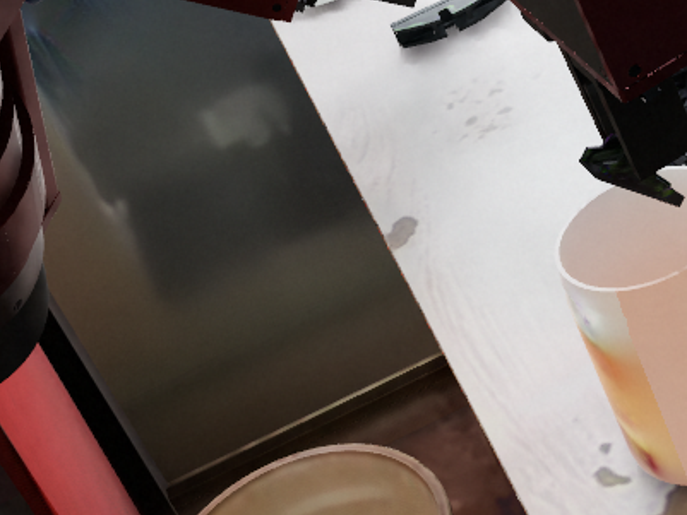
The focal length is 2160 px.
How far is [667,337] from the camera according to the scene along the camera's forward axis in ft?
2.901

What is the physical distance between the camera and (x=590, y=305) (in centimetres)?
89.0

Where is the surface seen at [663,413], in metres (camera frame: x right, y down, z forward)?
(0.136, 0.066, 0.912)

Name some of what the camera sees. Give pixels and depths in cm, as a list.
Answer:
- single black clip [607,170]: 87.1 cm
- pale orange cup [669,288]: 87.2 cm

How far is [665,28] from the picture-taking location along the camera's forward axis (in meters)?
0.769

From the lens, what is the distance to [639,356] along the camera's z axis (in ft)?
2.932

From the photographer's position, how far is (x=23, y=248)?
67.1 cm

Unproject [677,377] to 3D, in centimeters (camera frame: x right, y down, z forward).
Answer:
(13.9, 5.0, 89.7)

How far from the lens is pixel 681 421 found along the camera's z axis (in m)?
0.912

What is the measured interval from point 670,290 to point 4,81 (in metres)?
0.327

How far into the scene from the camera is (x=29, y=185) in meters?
0.660

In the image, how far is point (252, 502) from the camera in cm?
192.6
